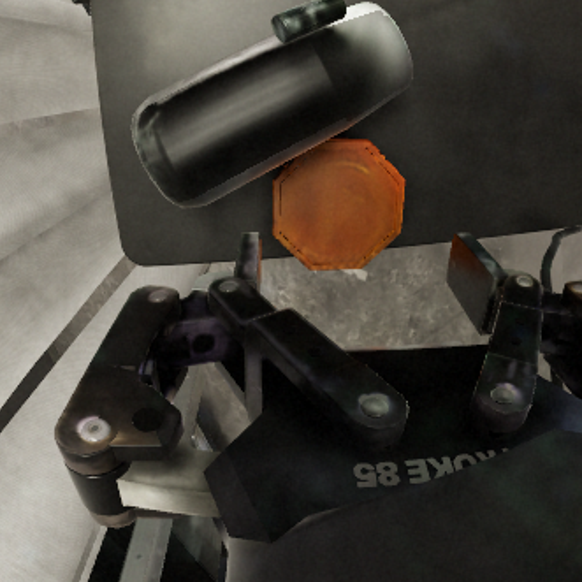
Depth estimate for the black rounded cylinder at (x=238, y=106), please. Roughly 14.9 cm.
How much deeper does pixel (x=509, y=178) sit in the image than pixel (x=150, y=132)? Roughly 6.1 cm.
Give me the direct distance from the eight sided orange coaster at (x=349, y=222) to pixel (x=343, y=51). Roughly 8.7 cm.
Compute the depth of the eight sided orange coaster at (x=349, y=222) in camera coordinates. Roughly 21.4 cm.
